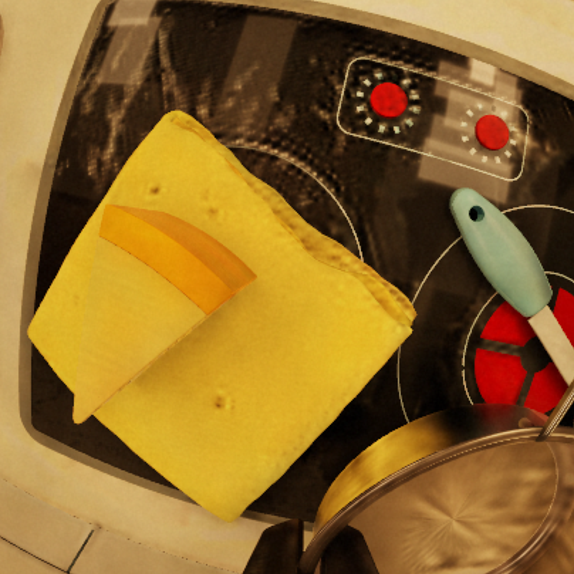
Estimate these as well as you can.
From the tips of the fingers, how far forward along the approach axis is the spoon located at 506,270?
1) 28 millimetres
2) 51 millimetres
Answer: 1)
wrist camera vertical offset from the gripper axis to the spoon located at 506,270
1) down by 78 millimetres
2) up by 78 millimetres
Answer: 2)
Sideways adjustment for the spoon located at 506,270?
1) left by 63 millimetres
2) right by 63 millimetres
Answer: 2)
